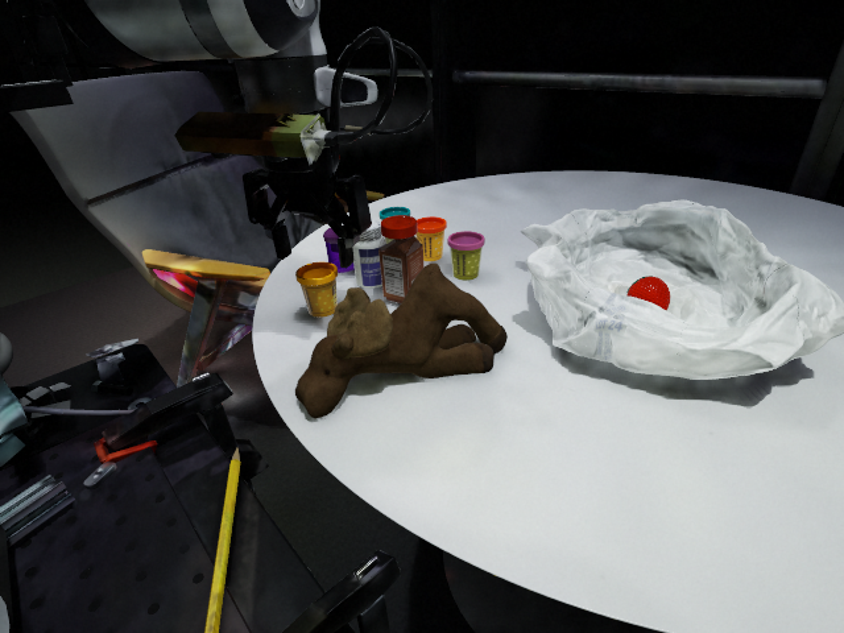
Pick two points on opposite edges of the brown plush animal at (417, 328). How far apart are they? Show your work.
True span ≈ 18.2 cm
Endpoints: (310, 358), (487, 310)
Apparent span = √((487 − 310)² + (358 − 310)²) = 183 px
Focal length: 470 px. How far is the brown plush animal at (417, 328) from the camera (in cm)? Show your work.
Distance = focal length × true span ÷ apparent span = 470 × 18.2 ÷ 183 = 46.7 cm
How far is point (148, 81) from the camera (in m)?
1.42
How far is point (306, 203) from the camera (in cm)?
52.3
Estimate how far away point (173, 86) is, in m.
1.49
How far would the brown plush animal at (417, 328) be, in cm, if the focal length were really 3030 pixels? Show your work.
Distance = focal length × true span ÷ apparent span = 3030 × 18.2 ÷ 183 = 301.3 cm
